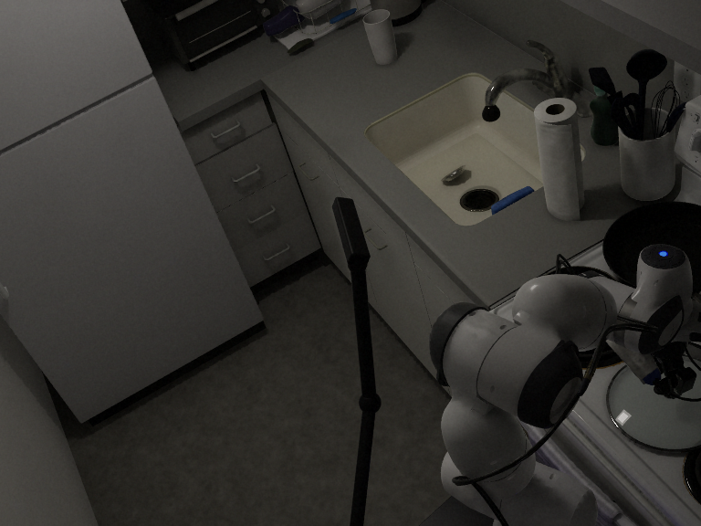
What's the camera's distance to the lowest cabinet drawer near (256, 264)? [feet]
Around 11.4 feet
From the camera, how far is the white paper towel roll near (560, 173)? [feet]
Around 7.0 feet
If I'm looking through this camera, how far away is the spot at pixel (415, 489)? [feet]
Around 9.5 feet
